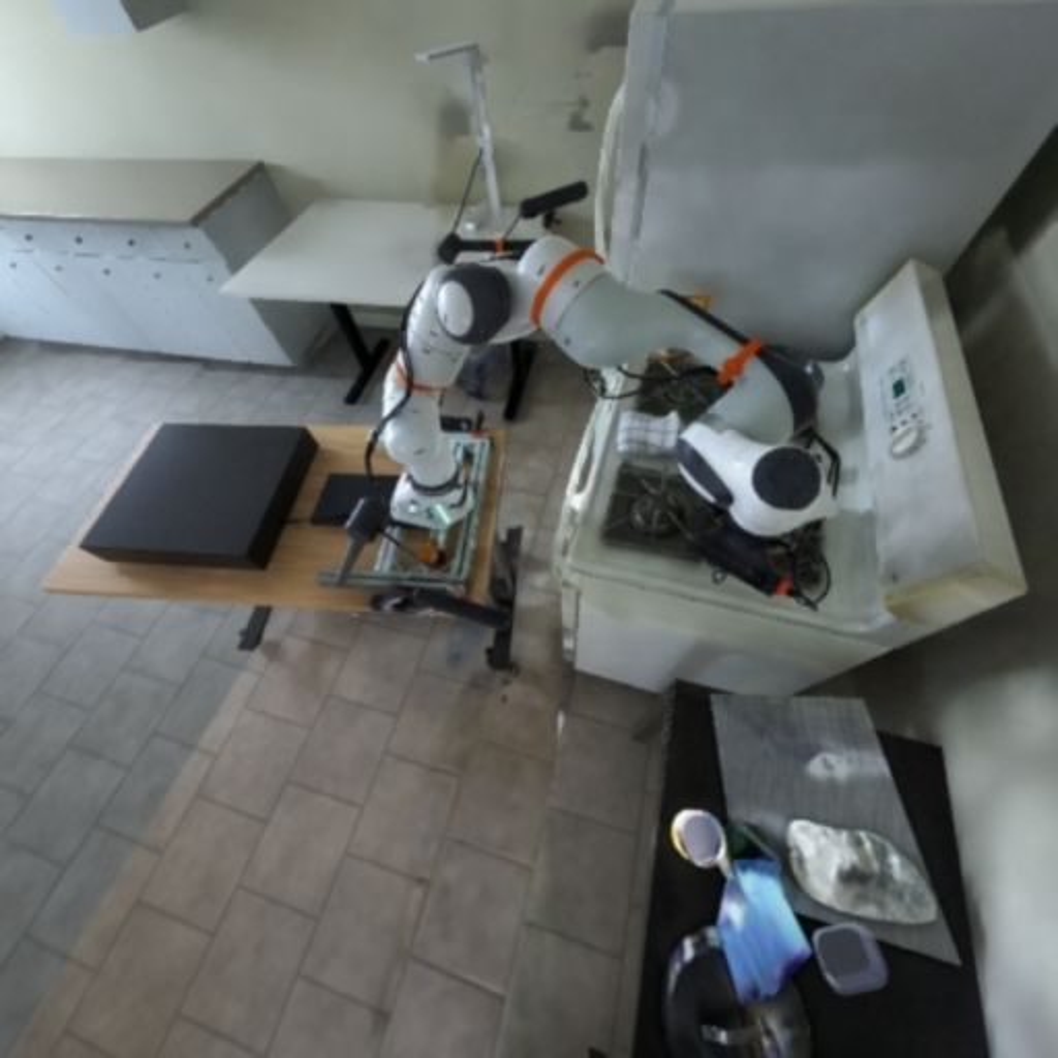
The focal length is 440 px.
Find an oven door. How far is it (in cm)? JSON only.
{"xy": [556, 563], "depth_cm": 107.3}
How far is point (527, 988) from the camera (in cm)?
125.6
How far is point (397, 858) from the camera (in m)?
1.44
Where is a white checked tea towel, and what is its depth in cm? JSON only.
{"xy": [660, 430], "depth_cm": 104.0}
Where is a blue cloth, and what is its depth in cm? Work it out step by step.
Position in the image: (749, 932)
Opposite edges: (721, 938), (793, 916)
Size in the image = √((793 - 721)² + (938 - 916)²) = 75 px
Real size ≈ 12.7 cm
Depth = focal length · real size / size in the image = 440 · 12.7 / 75 = 74.5 cm
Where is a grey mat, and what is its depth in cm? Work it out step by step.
Position in the image: (767, 734)
Opposite edges: (777, 851), (902, 804)
Size in the image = √((902 - 777)² + (851 - 804)²) = 134 px
Real size ≈ 25.2 cm
Depth = focal length · real size / size in the image = 440 · 25.2 / 134 = 82.7 cm
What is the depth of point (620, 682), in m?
1.66
